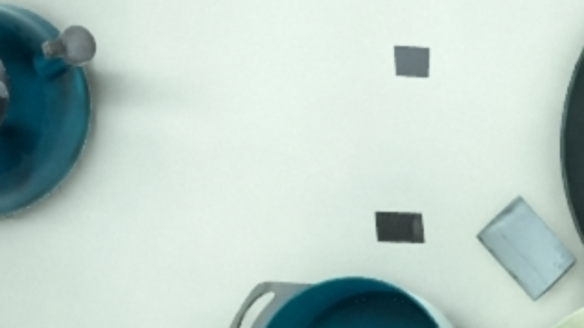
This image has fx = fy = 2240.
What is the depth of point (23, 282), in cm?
133.1
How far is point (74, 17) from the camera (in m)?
1.335
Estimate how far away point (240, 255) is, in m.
1.316
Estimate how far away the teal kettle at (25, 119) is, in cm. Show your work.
Physical size ~ 11.7 cm
Edge pixels: (25, 9), (25, 208)
Apparent size = 208 - 9 = 199 px
Distance = focal length * physical size / apparent size = 2240 * 11.7 / 199 = 131.7 cm
